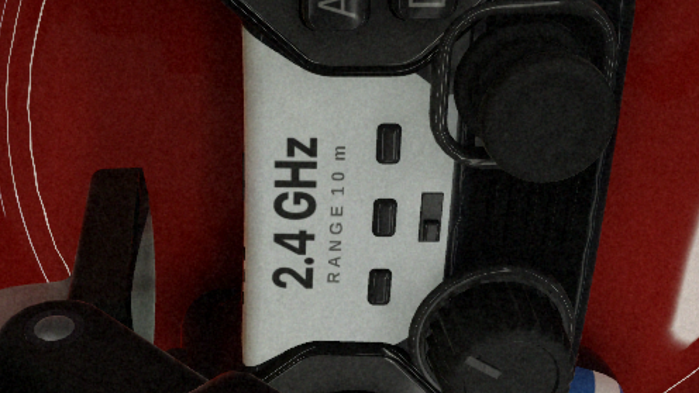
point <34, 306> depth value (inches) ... 4.3
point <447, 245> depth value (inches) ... 6.9
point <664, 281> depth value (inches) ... 9.0
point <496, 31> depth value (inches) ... 6.2
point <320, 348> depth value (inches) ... 7.1
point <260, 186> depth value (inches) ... 6.6
